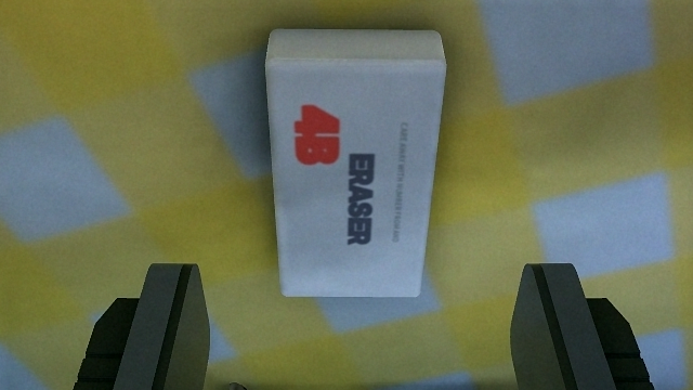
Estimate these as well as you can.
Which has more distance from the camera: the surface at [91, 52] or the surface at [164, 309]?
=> surface at [91, 52]
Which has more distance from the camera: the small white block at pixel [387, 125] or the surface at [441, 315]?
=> surface at [441, 315]
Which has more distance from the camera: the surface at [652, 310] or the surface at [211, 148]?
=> surface at [652, 310]
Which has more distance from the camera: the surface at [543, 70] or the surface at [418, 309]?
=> surface at [418, 309]
